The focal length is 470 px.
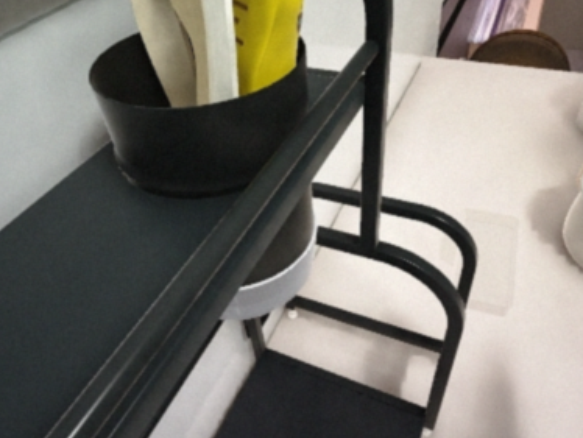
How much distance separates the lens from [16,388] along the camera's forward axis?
12.3 centimetres

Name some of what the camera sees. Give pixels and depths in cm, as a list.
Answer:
- light beige wooden utensil (169, 60): 19.9 cm
- black metal shelf (92, 259): 15.4 cm

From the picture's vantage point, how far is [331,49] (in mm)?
486

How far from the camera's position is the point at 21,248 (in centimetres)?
16.1

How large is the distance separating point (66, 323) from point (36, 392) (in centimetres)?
2.0

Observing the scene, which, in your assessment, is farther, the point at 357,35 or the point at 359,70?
the point at 357,35

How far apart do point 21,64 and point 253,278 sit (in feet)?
0.42

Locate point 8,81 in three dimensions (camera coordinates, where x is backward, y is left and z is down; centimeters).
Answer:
(-18.7, 11.3, -5.5)

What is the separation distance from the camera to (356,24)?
21.12 inches

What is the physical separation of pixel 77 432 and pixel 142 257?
0.07 meters

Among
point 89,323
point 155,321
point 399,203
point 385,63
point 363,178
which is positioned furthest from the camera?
point 399,203

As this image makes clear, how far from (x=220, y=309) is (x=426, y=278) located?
18.2cm

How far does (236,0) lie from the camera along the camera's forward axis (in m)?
0.15

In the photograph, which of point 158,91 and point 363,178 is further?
point 363,178

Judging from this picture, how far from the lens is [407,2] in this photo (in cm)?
72.6

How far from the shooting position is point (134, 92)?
20.3 centimetres

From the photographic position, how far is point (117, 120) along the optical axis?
0.517 ft

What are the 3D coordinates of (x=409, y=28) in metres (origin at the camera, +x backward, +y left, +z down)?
(-0.775, -0.197, -0.319)
